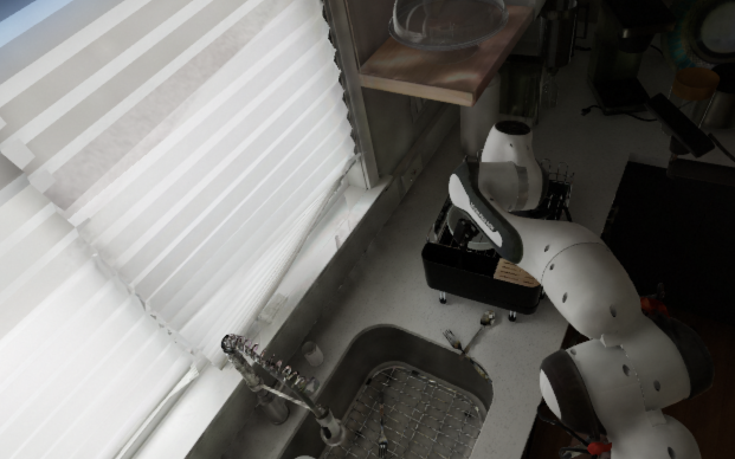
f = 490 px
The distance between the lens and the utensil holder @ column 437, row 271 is 1.26 m.
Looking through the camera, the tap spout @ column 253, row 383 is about 1.09 m away.
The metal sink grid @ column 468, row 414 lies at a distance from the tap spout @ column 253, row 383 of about 0.63 m.
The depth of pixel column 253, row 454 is 1.19 m.
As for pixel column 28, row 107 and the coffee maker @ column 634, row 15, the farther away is the coffee maker @ column 634, row 15.
